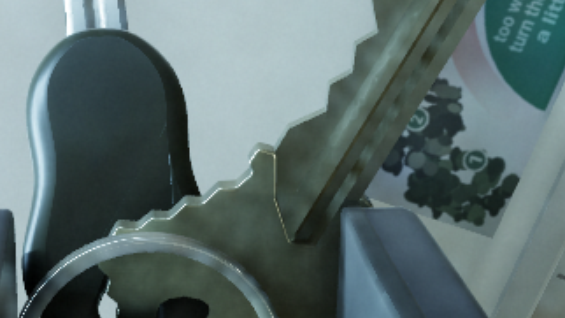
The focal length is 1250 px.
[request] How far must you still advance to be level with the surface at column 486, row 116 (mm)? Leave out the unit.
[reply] 253
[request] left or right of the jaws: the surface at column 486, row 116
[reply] right
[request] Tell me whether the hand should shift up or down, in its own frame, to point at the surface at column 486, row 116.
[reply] down
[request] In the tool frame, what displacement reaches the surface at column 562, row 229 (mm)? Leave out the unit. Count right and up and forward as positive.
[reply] 129, -89, 259
